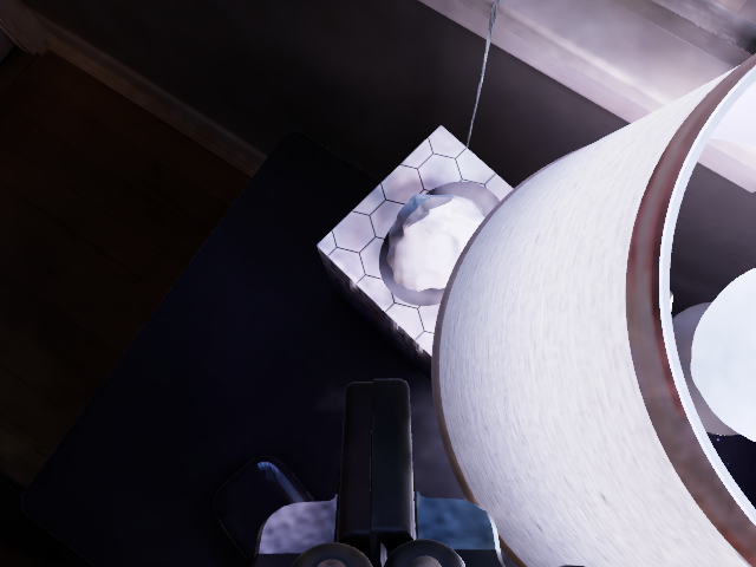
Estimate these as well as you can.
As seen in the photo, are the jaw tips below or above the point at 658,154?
below
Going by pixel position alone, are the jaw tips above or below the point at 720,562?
above
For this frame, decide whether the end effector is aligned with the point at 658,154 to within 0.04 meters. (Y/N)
N
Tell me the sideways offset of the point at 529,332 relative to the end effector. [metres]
0.043 meters to the right
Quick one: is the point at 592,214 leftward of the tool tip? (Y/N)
N
